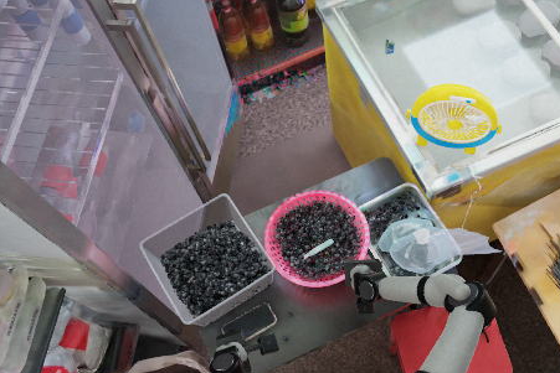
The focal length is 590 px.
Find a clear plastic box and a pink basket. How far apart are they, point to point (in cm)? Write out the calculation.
Clear plastic box: at (178, 232), depth ≈ 178.4 cm
Pink basket: at (334, 196), depth ≈ 180.7 cm
Gap across the image ≈ 48.8 cm
Depth gap = 180.7 - 178.4 = 2.3 cm
Distance = sqrt(gap across the image^2 + depth gap^2) = sqrt(48.8^2 + 2.3^2) = 48.9 cm
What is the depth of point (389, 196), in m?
1.871
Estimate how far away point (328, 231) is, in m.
1.804
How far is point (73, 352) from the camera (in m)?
1.838
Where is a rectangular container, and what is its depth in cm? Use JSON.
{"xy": [421, 200], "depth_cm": 186.0}
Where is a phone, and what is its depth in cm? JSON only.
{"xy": [256, 316], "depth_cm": 175.0}
